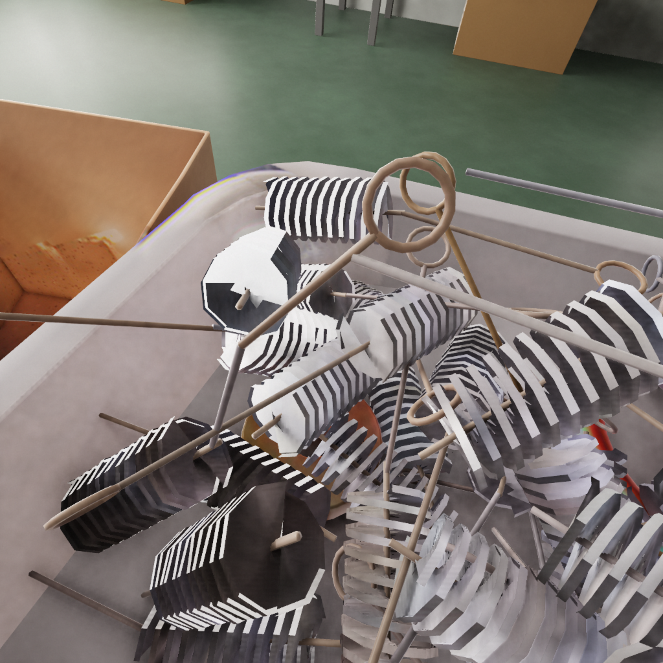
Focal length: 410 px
The spot at pixel x=500, y=614 from the spot at pixel x=514, y=656, distance, in centimetres? -> 0.6 cm
The spot at pixel x=201, y=269 from the spot at pixel x=154, y=146, distance, in centimetres? -> 60.7 cm
The spot at pixel x=493, y=343 from the spot at pixel x=305, y=400, distance, in centimetres? -> 5.6 cm
I want to know how far the spot at pixel x=154, y=146 is from the camera. In centimetres, please. -> 64.5 cm
Give the depth of the spot at pixel x=305, y=400 relative to the camera. In centimetres, please. -> 9.6 cm
Which has the lower depth value, the spot at pixel x=493, y=343 or the spot at pixel x=500, y=614? -> The spot at pixel x=500, y=614
What's the depth of the spot at pixel x=491, y=525 in this frame, in centimetres? -> 13.0 cm
So how far away from us is the spot at pixel x=514, y=656 in this picture, in centimetres? -> 6.1 cm
